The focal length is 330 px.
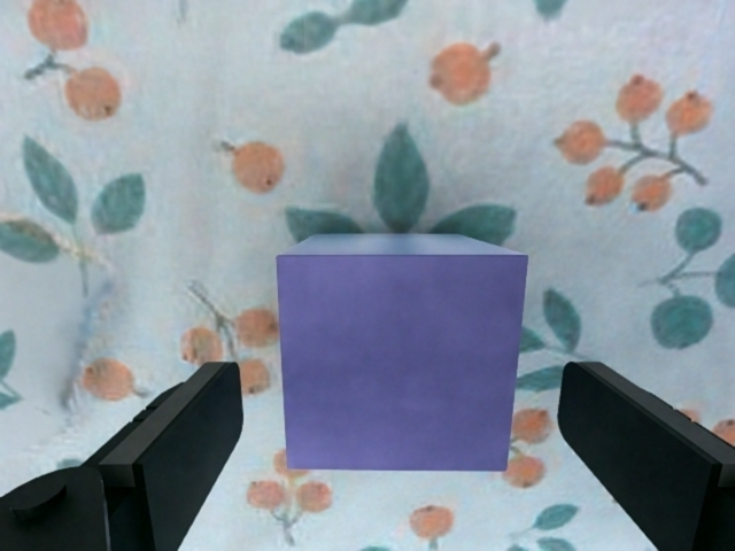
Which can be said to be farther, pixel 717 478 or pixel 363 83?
pixel 363 83

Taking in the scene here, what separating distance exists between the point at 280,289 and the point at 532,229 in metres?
0.13

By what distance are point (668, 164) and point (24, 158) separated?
0.978 ft

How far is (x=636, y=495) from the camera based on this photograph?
63 millimetres

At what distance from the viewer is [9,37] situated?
0.14 m

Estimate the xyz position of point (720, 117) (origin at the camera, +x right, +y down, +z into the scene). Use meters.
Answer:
(0.160, -0.072, 0.150)

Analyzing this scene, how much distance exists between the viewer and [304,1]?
5.47 inches

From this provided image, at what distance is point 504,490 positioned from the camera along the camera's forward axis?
7.50 inches

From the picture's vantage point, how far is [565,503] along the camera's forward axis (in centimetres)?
19.2

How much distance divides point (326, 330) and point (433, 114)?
0.11 meters

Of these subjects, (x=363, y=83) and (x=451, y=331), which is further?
(x=363, y=83)

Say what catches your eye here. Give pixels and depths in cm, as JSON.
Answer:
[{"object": "purple cube", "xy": [392, 310], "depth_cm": 9.4}]

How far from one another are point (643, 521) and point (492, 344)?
4.6cm

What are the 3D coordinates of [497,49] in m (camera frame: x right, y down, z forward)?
(0.057, -0.098, 0.144)

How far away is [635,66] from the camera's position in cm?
14.6

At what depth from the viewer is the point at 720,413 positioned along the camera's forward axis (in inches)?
7.11

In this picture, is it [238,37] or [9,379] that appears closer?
[238,37]

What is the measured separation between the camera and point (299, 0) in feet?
0.46
